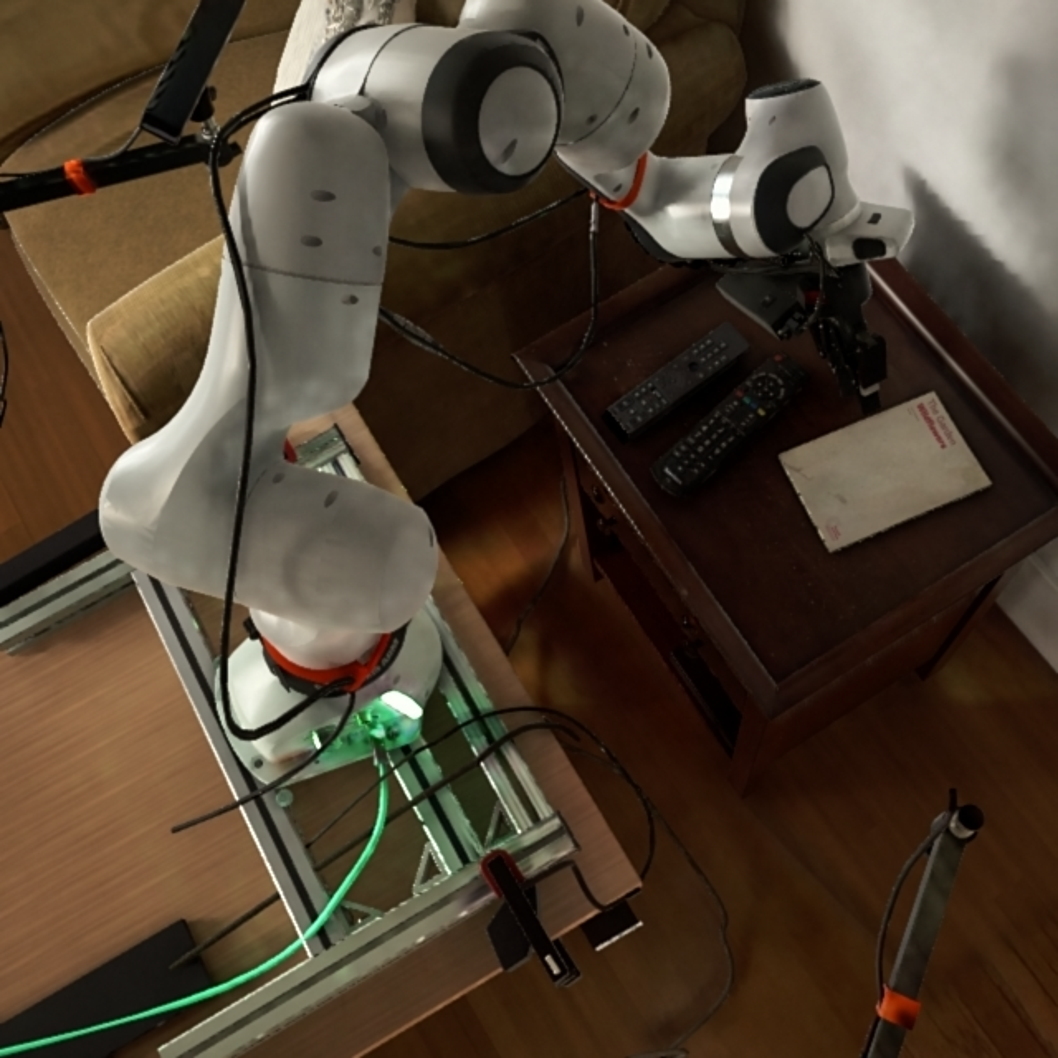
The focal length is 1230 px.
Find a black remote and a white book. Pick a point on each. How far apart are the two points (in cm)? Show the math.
Black remote: pixel (718, 428), depth ≈ 134.6 cm
White book: pixel (872, 496), depth ≈ 131.7 cm
Gap across the image ≈ 17.7 cm
Depth gap = 134.6 − 131.7 = 2.9 cm
Distance = √(gap across the image² + depth gap²) = √(17.7² + 2.9²) = 17.9 cm
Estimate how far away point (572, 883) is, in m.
1.158
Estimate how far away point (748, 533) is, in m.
1.325
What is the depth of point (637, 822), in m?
1.869
